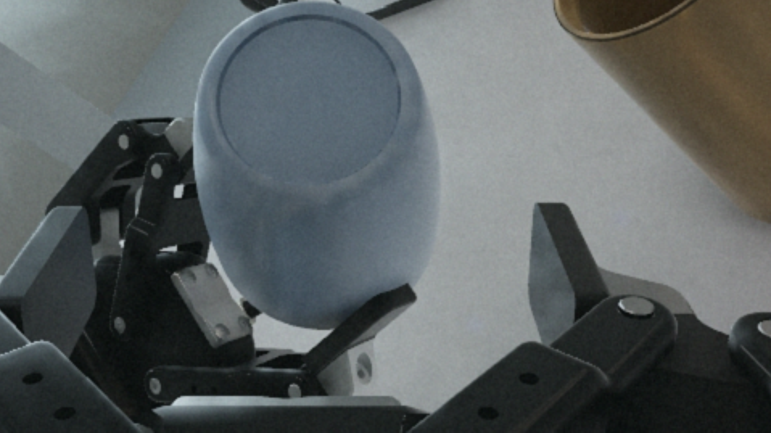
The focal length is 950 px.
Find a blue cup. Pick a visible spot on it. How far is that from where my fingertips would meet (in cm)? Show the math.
Where the fingertips would meet: pixel (314, 221), depth ≈ 19.8 cm
Blue cup: pixel (298, 155), depth ≈ 22.6 cm
Ahead = object depth - fingertip depth = 22.6 - 19.8 = 2.8 cm
Right of the fingertips ≈ -0.5 cm
Down from the fingertips ≈ -1.3 cm
Straight-line distance = sqrt(ahead^2 + right^2 + down^2) = sqrt(2.8^2 + (-0.5)^2 + (-1.3)^2) = 3.1 cm
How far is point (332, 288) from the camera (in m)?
0.268
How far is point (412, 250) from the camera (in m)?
0.275
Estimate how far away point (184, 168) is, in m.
0.325
